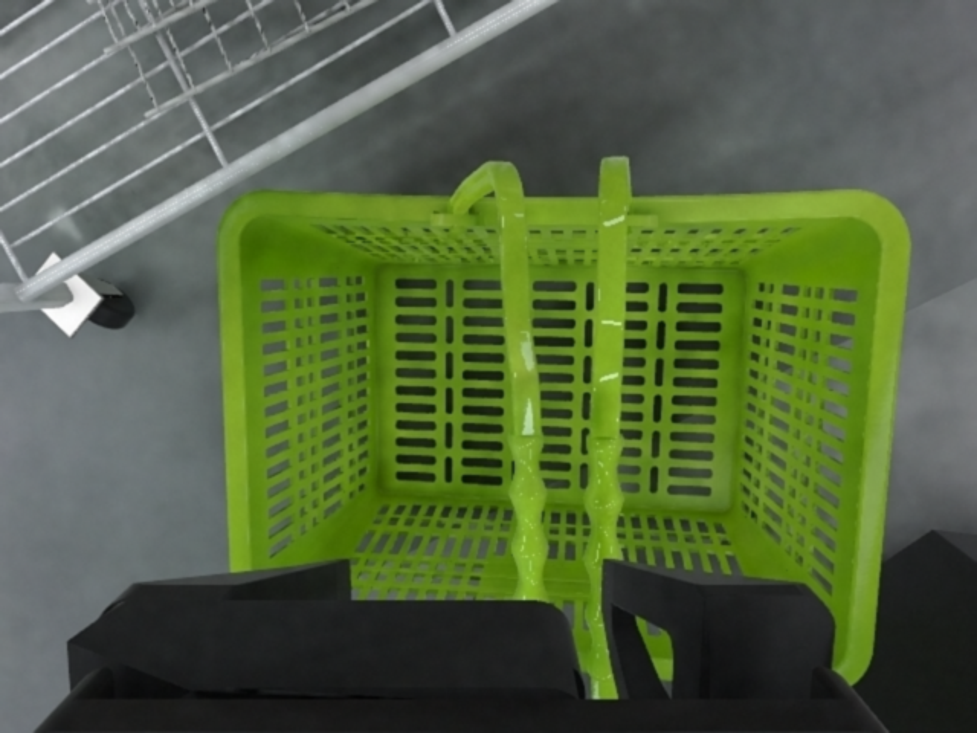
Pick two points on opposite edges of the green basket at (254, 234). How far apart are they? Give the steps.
Real size ≈ 34.4 cm
Edge pixels: (222, 392), (889, 454)
Apparent size = √((889 − 222)² + (454 − 392)²) = 670 px
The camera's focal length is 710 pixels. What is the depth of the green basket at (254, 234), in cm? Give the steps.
Depth = focal length × real size ÷ apparent size = 710 × 34.4 ÷ 670 = 36.5 cm
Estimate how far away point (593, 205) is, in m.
0.348
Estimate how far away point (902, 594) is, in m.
0.458
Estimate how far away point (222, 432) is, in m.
0.590
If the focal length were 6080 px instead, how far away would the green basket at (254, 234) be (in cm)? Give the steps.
Depth = focal length × real size ÷ apparent size = 6080 × 34.4 ÷ 670 = 312.2 cm
